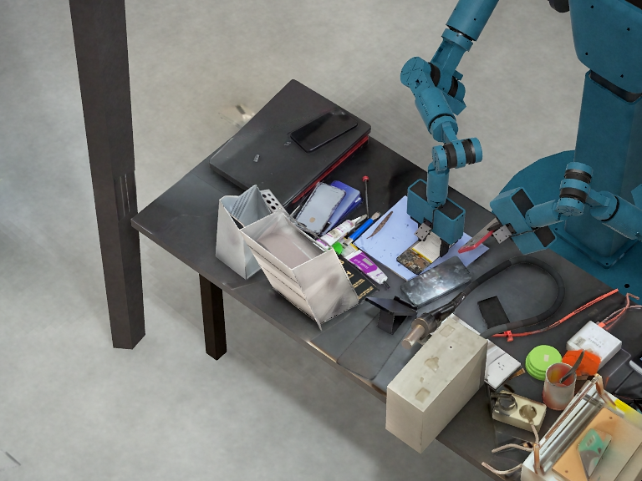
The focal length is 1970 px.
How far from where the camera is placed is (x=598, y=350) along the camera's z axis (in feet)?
14.288

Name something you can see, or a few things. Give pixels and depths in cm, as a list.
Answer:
- light blue rectangular sheet (404,230): 460.8 cm
- beige power strip (507,409): 424.9 cm
- hot air station (437,384): 413.9 cm
- black laptop (266,141): 473.2 cm
- mottled grey phone (444,280): 450.2 cm
- white glue tube (333,234): 458.6 cm

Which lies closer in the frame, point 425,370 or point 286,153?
point 425,370

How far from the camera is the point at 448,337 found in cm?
421.6

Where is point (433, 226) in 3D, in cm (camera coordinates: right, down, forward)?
(25.6, -3.1, 447.3)

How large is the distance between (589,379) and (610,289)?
10.30 inches

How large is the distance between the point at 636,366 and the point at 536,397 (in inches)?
9.41

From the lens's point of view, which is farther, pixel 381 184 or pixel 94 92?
pixel 381 184

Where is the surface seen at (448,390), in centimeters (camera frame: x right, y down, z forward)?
(26.9, 31.7, 415.8)

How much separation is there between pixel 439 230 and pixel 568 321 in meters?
0.357

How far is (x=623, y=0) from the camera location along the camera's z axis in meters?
4.202

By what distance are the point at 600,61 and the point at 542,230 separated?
0.414 meters

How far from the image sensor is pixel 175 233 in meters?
4.615

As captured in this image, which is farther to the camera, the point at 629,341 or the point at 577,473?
the point at 629,341

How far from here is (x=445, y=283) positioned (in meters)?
4.496

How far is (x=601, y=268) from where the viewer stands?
483.4cm

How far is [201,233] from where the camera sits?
4615mm

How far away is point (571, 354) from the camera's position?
14.258 ft
